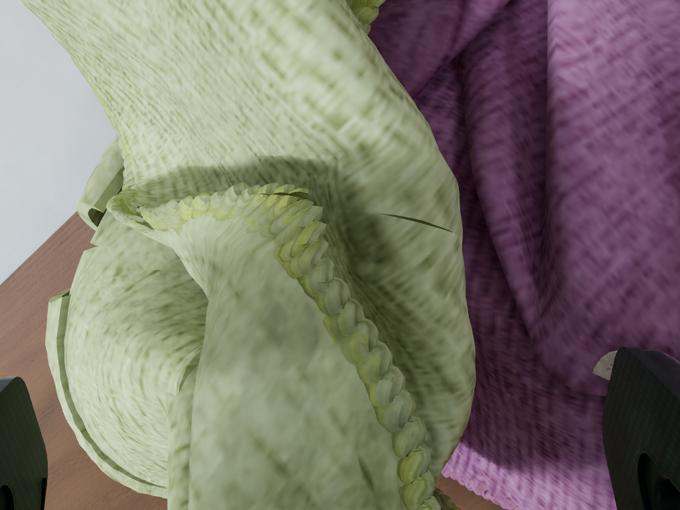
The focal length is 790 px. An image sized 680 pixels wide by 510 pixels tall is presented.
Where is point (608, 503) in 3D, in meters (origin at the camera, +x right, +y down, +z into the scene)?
(0.047, 0.044, 0.140)

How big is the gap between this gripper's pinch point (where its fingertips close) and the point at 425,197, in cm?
3.1

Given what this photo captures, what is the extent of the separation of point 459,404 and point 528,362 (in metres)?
0.034

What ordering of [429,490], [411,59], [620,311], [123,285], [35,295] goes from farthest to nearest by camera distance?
[35,295], [123,285], [411,59], [620,311], [429,490]

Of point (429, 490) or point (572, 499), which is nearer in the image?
point (429, 490)

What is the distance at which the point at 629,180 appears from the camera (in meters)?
0.118

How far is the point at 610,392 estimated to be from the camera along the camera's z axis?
0.095 meters

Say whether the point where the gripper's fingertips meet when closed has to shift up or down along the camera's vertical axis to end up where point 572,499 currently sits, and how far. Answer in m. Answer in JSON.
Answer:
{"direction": "down", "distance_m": 0.027}

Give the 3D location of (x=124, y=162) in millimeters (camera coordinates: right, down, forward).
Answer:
(-47, -20, 175)

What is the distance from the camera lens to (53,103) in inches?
12.74

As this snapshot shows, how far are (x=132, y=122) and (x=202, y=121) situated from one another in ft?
0.124

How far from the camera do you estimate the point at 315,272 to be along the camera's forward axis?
9.2cm

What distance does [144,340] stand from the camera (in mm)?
150

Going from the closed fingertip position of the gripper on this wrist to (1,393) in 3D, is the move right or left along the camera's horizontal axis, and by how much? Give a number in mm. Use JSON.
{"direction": "left", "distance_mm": 34}

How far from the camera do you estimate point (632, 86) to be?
0.404 ft

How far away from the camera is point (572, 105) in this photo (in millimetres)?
124

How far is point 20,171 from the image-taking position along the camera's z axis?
1.146 ft

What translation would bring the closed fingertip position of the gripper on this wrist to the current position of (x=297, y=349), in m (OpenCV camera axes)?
(-0.002, -0.008, -0.005)

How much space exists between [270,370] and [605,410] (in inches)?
1.62

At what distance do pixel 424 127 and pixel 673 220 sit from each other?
3.9 cm

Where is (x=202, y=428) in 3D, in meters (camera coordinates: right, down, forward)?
(-0.016, 0.020, 0.094)

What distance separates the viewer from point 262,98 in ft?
0.358

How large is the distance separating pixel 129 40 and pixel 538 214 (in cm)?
7.5

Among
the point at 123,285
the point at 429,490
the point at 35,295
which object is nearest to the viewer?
the point at 429,490

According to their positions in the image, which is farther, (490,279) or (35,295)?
(35,295)

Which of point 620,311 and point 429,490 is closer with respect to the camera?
point 429,490

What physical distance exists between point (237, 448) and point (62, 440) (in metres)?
0.264
